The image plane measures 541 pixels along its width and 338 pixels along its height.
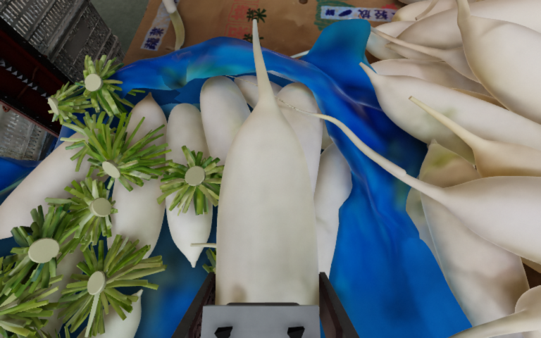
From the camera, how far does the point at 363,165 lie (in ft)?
0.863

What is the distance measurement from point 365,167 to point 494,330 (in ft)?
0.492

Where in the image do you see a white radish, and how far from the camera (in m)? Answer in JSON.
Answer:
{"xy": [278, 232], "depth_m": 0.135}

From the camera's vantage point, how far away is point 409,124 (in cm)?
26.6

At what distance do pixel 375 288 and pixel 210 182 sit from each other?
199 mm

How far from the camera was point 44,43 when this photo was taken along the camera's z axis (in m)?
0.955

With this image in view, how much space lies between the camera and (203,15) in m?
0.491

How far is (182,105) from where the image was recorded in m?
0.361

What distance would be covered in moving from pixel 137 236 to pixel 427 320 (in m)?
0.293

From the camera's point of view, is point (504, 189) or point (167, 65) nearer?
point (504, 189)

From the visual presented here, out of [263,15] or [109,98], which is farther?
[263,15]

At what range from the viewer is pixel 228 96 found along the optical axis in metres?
0.342

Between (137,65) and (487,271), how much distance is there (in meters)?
0.436

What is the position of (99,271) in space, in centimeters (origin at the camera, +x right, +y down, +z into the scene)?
(-17.5, 10.5, 26.5)

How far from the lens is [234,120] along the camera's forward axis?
0.326 meters

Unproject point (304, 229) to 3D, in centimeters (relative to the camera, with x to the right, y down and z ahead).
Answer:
(1.9, 3.4, 14.3)

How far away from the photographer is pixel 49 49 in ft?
3.157

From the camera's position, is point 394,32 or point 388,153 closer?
point 388,153
